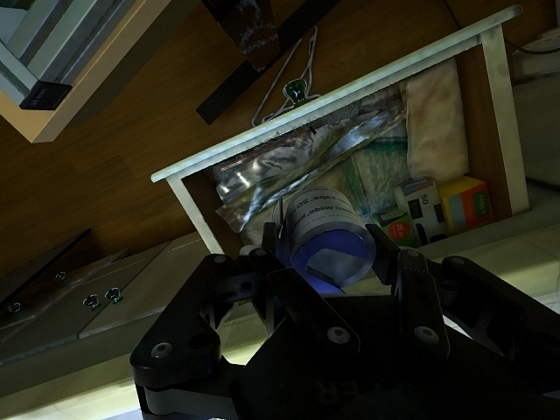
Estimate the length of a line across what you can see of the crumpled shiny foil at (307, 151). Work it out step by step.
Actual size: about 25.7 cm
Opposite edges: (219, 215), (356, 116)
Size in pixels = sqrt((356 - 219)^2 + (215 - 116)^2) = 169 px
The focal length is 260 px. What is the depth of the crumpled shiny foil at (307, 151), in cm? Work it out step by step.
Distance from the camera = focal length * actual size / size in pixels = 260 * 25.7 / 169 = 39.5 cm
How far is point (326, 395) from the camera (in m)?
0.062
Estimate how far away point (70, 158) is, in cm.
116.7
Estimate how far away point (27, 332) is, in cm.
71.5
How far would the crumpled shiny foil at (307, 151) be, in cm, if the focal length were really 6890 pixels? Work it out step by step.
Distance from the camera = focal length * actual size / size in pixels = 6890 * 25.7 / 169 = 1047.8 cm
